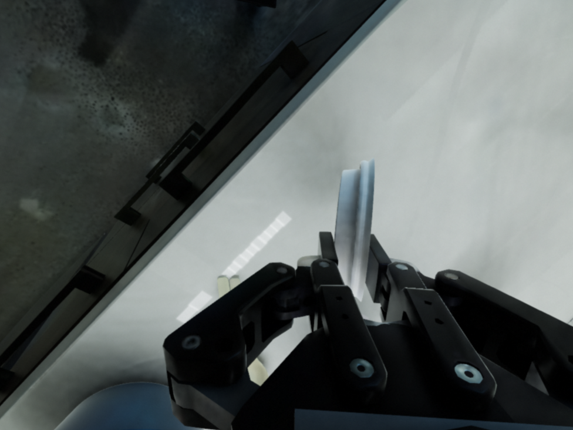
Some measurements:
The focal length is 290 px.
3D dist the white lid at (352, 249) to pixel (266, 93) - 33.9 cm
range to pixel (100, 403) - 25.2 cm
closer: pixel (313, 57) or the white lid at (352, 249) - the white lid at (352, 249)
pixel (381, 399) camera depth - 6.8 cm
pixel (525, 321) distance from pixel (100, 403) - 31.6 cm
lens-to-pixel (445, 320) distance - 8.5 cm
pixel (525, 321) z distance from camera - 9.2 cm
